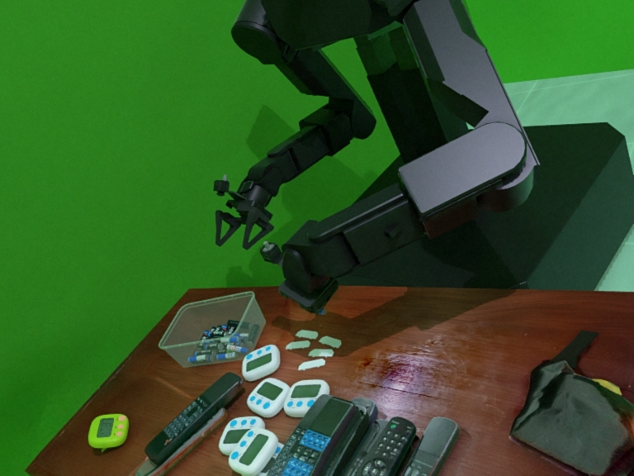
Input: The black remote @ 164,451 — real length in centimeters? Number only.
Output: 19.8
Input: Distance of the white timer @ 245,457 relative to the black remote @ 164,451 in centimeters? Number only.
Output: 17.6
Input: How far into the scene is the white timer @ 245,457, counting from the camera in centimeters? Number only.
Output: 91.1
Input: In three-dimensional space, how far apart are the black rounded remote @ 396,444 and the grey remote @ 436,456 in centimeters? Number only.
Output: 5.4
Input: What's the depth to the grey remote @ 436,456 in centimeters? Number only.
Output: 78.9
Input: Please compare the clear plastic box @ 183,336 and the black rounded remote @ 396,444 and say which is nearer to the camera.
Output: black rounded remote
